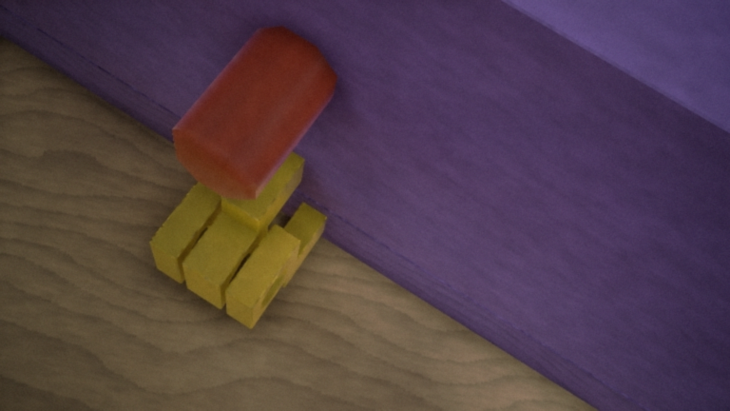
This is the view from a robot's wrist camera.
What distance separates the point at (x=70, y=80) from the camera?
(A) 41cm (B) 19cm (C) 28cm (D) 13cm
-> B
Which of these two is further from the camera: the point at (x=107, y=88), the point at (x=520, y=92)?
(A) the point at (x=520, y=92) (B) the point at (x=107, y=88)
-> B
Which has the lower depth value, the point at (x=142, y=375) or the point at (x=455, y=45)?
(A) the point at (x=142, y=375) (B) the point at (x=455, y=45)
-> B
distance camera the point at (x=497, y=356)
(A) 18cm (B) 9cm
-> A
